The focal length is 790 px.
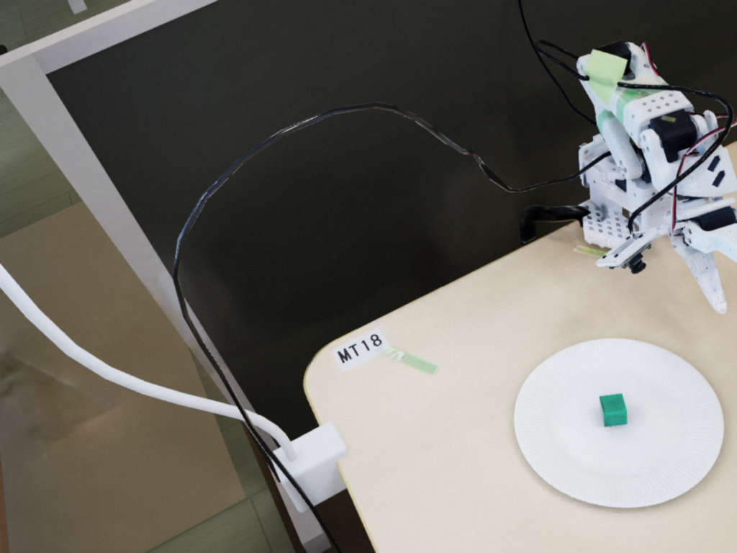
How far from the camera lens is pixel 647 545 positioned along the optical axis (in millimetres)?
628

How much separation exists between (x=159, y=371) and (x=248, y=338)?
72.6cm

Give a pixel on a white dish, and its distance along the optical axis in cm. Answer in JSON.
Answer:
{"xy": [571, 389], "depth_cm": 74.8}

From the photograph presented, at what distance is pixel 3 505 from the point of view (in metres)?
1.771

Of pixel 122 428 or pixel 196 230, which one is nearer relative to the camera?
pixel 196 230

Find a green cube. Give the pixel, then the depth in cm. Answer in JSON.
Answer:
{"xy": [611, 410], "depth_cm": 69.6}

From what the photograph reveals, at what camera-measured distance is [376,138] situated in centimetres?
120.4

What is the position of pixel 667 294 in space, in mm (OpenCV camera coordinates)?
(305, 18, 803)

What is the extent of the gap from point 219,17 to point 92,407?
4.061ft

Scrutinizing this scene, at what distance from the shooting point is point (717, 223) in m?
0.670

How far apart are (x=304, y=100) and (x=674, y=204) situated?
0.604 meters

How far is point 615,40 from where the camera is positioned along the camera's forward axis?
1289 mm

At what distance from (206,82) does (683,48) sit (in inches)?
32.82

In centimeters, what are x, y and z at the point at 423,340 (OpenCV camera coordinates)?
(5.9, 6.8, 83.9)

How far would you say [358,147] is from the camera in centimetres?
119.9

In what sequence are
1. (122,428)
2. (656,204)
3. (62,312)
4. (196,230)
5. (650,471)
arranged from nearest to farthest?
(650,471) < (656,204) < (196,230) < (122,428) < (62,312)

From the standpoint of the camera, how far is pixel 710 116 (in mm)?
691

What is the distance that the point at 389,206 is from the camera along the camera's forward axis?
1.289m

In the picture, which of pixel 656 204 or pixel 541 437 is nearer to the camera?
pixel 541 437
